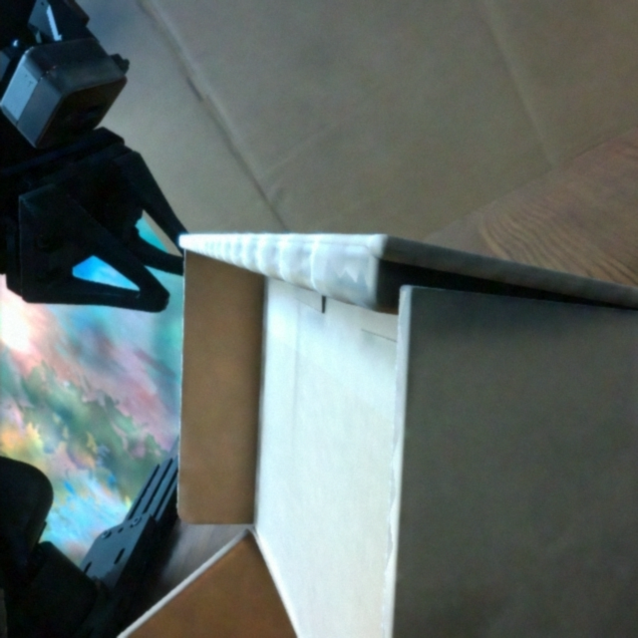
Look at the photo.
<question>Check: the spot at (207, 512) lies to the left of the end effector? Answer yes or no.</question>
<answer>Yes</answer>
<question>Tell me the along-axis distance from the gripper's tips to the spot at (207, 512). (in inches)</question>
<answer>The spot at (207, 512) is 6.0 inches ahead.</answer>
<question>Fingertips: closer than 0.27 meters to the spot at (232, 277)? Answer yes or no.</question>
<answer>Yes</answer>
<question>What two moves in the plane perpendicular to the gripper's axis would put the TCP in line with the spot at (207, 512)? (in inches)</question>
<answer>Move the gripper 2.0 inches to the left and 3.0 inches down.</answer>
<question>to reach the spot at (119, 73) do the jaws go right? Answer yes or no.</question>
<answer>No</answer>
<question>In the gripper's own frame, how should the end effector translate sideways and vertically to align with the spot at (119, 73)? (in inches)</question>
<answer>Aligning the claw with the spot at (119, 73) in the gripper's own frame takes 3.5 inches to the left and 5.1 inches up.</answer>
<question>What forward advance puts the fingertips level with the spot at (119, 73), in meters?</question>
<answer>That'd be 0.176 meters.</answer>
